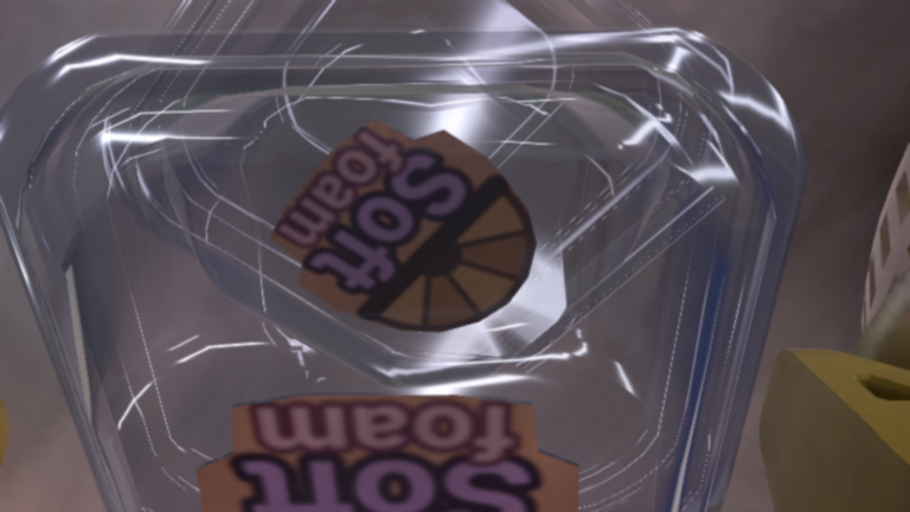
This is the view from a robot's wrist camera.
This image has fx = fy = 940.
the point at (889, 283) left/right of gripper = Right.
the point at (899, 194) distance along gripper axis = 2.1in.
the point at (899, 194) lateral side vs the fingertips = Right.
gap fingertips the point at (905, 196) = 3.9in.
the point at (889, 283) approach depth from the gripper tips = 1.5in.
